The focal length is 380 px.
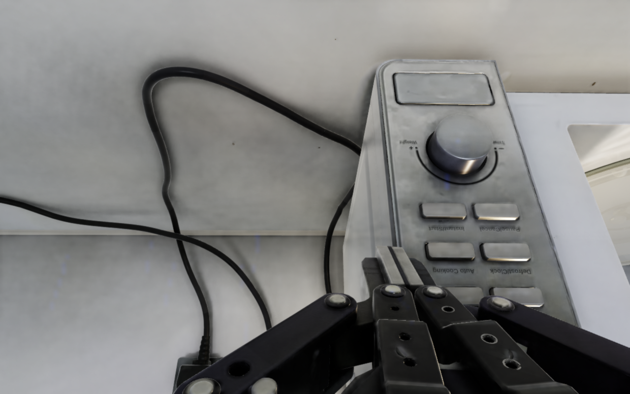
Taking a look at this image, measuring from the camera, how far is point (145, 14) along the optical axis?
23.8cm

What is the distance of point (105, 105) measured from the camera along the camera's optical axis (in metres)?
0.310

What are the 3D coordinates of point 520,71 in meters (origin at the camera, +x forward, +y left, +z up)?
(0.276, -0.149, 0.091)

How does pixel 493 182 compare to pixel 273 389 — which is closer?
pixel 273 389

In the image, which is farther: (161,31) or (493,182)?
(161,31)

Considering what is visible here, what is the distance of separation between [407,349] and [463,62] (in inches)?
8.58

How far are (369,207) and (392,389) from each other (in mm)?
194

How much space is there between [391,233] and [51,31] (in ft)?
0.832

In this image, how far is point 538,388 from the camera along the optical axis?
2.82 inches

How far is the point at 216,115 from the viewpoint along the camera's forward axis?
320 mm

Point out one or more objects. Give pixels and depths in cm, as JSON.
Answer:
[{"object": "black power cable", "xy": [153, 78], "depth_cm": 26.6}, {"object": "power cord", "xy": [75, 220], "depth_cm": 47.1}]

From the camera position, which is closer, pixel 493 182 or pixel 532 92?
pixel 493 182

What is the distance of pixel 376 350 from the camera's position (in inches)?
4.04

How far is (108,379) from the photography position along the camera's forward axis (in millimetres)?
441

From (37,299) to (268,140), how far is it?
39.0 cm

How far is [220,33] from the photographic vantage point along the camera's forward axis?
250mm

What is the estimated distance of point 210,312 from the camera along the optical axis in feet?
1.566

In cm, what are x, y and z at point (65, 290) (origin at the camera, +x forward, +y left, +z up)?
(49.3, 32.4, -12.1)
